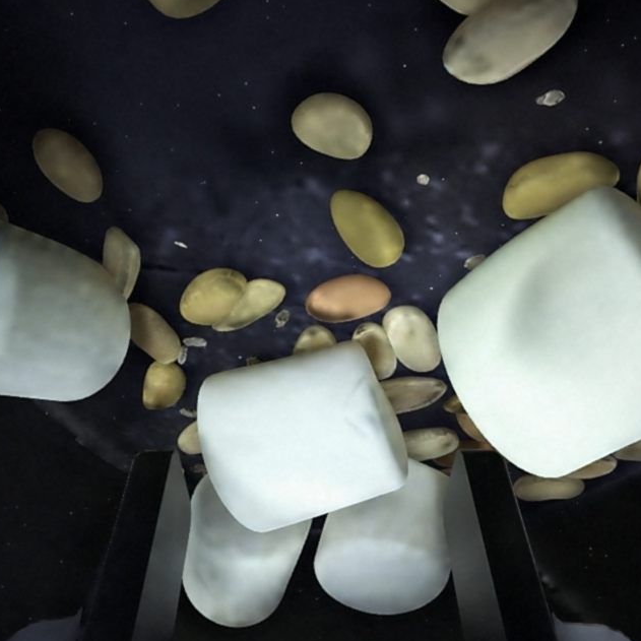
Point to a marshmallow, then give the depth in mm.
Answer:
(350, 437), 90 mm

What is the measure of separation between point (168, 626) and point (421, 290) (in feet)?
0.23

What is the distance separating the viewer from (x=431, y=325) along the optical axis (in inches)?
4.04

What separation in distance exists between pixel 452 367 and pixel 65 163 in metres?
0.07

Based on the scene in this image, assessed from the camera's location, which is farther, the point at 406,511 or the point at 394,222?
the point at 406,511

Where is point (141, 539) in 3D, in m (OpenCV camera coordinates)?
(-0.025, 0.031, 0.080)

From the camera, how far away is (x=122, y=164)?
9.0cm

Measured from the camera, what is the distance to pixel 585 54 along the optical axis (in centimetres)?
7.5

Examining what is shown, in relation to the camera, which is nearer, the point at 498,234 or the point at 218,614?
the point at 498,234

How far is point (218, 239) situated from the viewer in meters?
0.10

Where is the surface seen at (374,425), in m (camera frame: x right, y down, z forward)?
(0.009, 0.017, 0.090)

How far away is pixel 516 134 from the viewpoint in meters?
0.08

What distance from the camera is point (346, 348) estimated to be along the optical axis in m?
0.10

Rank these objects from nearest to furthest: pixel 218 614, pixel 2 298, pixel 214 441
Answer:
pixel 2 298 → pixel 214 441 → pixel 218 614

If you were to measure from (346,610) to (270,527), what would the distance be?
0.06 metres

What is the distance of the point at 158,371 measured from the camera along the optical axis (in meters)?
0.12

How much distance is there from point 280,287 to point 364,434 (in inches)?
1.16

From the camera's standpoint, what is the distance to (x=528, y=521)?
14.3cm

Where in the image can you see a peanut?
(85, 183)
